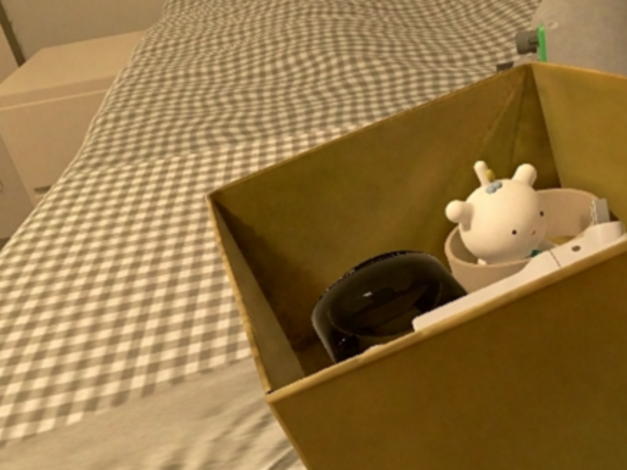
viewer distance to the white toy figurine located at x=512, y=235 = 0.38 m
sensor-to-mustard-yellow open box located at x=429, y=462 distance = 0.23 m
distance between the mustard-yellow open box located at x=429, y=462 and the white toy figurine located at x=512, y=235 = 0.17 m
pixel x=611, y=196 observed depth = 0.40 m
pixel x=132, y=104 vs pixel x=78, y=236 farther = pixel x=132, y=104
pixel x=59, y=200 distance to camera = 0.82 m
